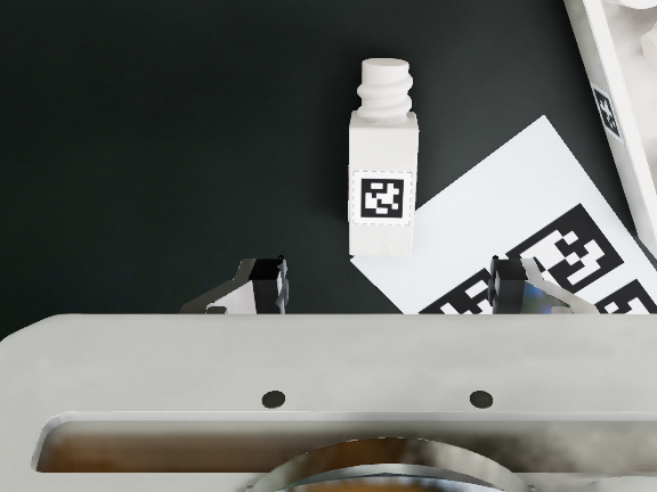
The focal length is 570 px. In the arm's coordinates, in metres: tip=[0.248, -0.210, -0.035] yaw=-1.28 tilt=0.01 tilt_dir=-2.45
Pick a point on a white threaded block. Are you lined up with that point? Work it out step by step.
White threaded block: pixel (374, 125)
Where the gripper would land: (387, 204)
Gap right in the picture ≈ -0.005 m
Gap up in the picture ≈ 0.035 m
Picture right, in the arm's axes = (cos(yaw), sin(yaw)) = (cos(-1.28), sin(-1.28)) = (0.287, -0.958)
Picture up, in the arm's axes = (-sin(yaw), cos(yaw)) = (0.958, 0.287)
Move = gap right × picture right + gap up × picture up = -0.005 × (0.287, -0.958) + 0.035 × (0.958, 0.287) = (0.032, 0.015) m
Goal = tip + move = (0.248, -0.210) + (0.032, 0.015) = (0.280, -0.195) m
Length of the move = √(0.032² + 0.015²) = 0.035 m
Lined up (within 0.02 m)? 0.035 ≥ 0.02, so no
